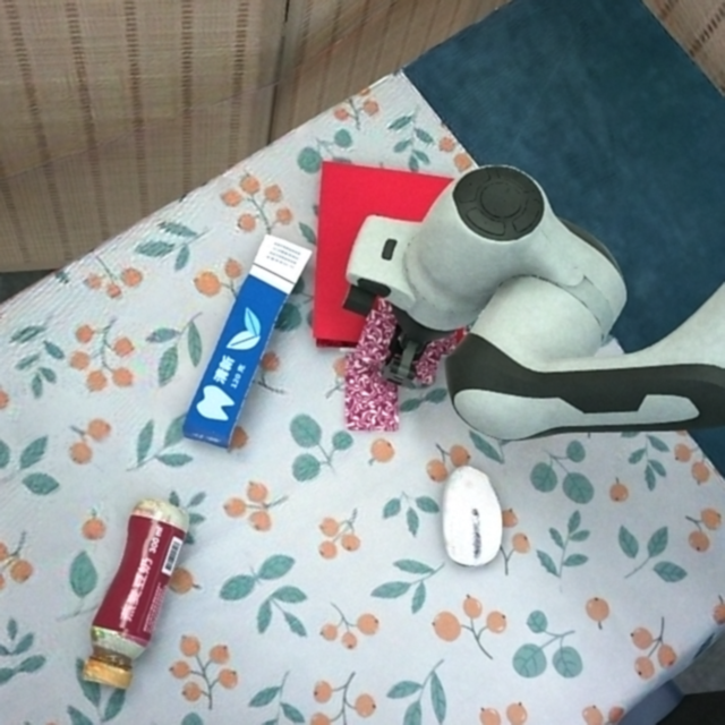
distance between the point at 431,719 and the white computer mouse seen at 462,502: 0.216 m
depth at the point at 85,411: 1.172 m
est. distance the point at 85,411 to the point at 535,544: 0.485 m
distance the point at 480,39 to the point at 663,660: 0.749 m
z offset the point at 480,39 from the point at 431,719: 0.264 m
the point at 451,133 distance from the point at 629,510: 0.478 m
